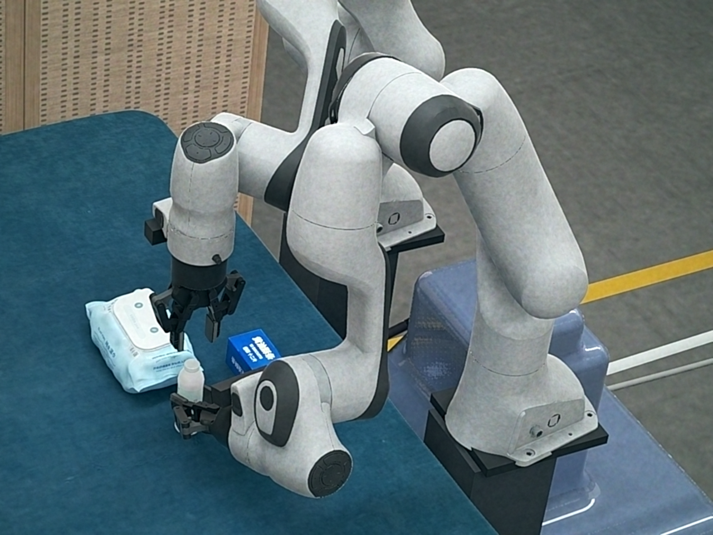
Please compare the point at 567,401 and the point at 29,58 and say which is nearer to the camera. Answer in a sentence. The point at 567,401 sits closer.
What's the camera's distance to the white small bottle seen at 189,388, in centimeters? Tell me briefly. Depth: 296 cm.
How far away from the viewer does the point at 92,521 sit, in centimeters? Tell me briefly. 286 cm from the camera.
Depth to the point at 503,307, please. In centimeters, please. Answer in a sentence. That's 292 cm.
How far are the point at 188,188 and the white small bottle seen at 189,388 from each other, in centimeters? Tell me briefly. Approximately 35 cm.
